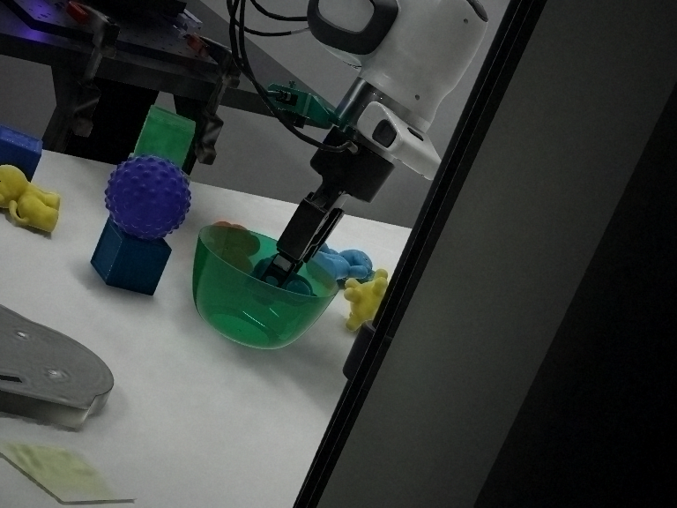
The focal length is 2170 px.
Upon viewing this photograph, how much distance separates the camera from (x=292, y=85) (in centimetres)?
212.3

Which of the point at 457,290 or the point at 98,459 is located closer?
the point at 457,290

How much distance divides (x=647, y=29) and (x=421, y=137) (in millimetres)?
1023

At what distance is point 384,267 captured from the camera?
263.5cm

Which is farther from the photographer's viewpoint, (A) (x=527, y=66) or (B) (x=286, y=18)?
(B) (x=286, y=18)

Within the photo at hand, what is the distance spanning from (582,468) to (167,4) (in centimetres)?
173.9

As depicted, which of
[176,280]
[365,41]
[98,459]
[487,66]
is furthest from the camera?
[176,280]

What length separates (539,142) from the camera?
1154mm

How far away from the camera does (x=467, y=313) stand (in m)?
1.178

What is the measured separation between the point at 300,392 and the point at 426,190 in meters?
1.110

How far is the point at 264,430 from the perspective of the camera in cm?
198.4

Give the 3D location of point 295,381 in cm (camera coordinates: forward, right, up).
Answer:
(213.9, -4.2, -12.5)

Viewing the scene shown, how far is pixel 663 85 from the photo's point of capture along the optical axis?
3.574 ft

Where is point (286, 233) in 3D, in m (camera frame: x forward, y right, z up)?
(2.121, -0.051, 0.020)

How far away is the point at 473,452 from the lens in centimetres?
115.6

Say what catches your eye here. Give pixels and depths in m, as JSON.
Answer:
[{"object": "yellow toy", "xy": [46, 216], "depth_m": 2.228}, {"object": "purple ball", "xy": [145, 187], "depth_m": 2.133}, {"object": "green bowl", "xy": [275, 310], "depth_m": 2.124}, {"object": "dark blue block", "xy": [140, 273], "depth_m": 2.180}]

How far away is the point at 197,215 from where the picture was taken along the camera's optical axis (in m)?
2.518

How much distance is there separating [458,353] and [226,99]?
1.539 metres
